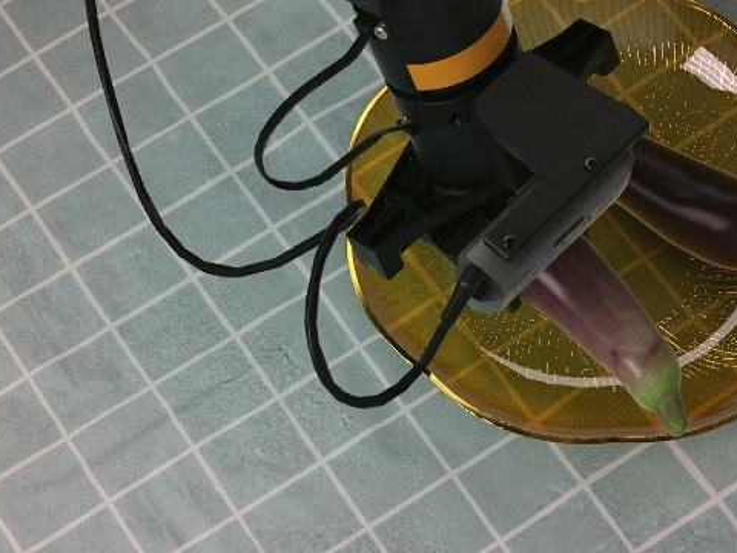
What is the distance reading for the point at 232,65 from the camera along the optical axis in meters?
1.05

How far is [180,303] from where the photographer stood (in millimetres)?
989

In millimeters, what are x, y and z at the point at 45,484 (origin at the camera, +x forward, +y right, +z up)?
(948, -154, -99)

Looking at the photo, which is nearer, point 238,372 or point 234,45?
point 238,372

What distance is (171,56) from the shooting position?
3.446 feet

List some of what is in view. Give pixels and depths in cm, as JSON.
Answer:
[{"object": "purple eggplant", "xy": [634, 358], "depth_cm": 86.4}]

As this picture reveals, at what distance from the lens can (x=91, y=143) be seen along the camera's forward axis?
3.380 feet

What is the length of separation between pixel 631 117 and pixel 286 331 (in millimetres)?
264

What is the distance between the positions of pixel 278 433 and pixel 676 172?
0.752 feet

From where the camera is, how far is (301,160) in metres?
1.02

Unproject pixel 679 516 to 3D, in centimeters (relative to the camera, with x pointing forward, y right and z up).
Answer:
(93.2, 14.5, -11.2)

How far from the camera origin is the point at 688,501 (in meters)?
0.94

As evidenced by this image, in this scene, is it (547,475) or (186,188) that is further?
(186,188)

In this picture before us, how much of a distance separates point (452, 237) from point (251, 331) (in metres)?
0.17

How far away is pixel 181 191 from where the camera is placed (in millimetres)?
1016

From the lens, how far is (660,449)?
0.94 meters

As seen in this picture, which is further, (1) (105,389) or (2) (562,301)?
(1) (105,389)

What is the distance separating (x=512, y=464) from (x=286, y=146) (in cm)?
20.6
